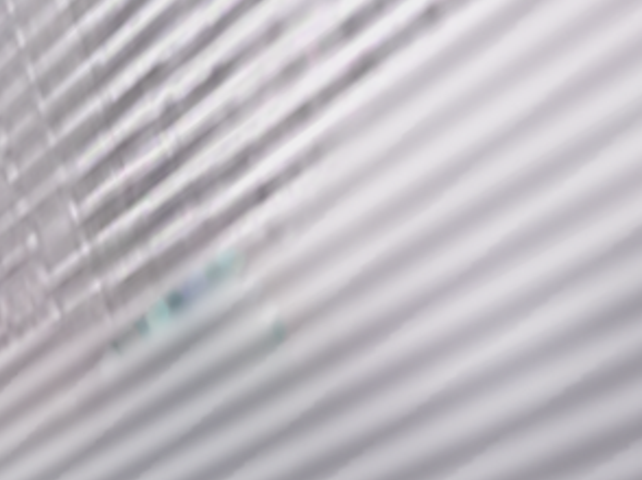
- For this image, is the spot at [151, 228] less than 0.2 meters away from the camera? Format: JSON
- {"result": true}
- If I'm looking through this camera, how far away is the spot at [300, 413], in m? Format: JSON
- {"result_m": 0.136}
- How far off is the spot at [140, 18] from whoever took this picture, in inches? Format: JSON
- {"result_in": 5.9}
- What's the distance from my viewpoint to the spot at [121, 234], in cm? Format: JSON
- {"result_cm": 15.3}
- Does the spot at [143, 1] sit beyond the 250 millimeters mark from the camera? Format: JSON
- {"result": false}
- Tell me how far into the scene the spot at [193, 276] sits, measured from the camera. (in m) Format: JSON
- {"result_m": 0.146}
